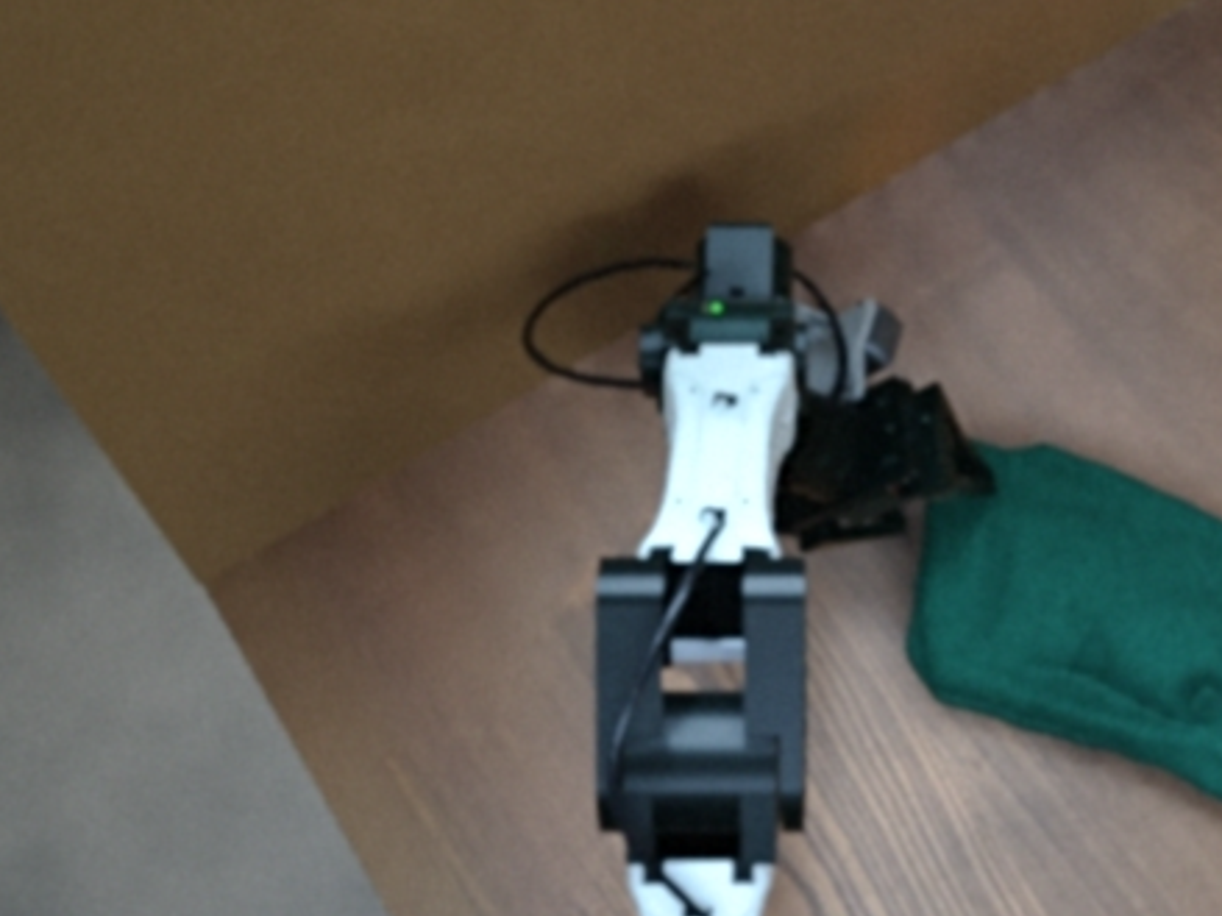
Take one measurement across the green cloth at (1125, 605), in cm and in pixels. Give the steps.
True span: about 16.2 cm
Endpoints: (1077, 745), (1165, 493)
Apparent span = sqrt((1165 - 1077)^2 + (745 - 493)^2) = 267 px
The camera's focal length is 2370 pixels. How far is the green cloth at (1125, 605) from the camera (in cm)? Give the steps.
Depth = focal length * true span / apparent span = 2370 * 16.2 / 267 = 143.8 cm
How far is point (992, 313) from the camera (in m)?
1.52
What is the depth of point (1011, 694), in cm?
136.6
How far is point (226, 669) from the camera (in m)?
2.16
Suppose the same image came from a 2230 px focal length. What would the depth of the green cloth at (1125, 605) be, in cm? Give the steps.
Depth = focal length * true span / apparent span = 2230 * 16.2 / 267 = 135.3 cm
